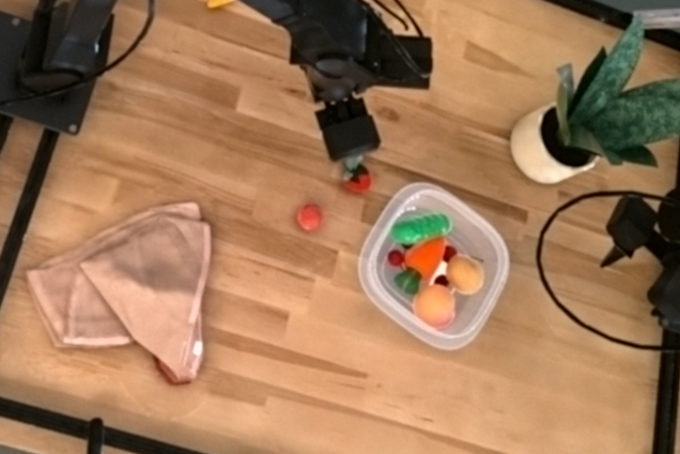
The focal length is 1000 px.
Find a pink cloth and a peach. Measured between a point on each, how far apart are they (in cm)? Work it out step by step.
Pink cloth: pixel (75, 304), depth ≈ 113.8 cm
Peach: pixel (432, 303), depth ≈ 121.9 cm
Offset across the image ≈ 42.1 cm
Depth offset = 121.9 - 113.8 = 8.1 cm
Distance = √(offset across the image² + depth offset²) = √(42.1² + 8.1²) = 42.9 cm
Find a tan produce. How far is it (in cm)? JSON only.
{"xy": [463, 280], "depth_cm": 124.8}
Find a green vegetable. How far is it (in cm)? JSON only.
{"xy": [435, 228], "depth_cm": 125.5}
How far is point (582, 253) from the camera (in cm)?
135.7
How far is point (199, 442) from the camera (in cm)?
114.8
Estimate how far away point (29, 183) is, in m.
1.17
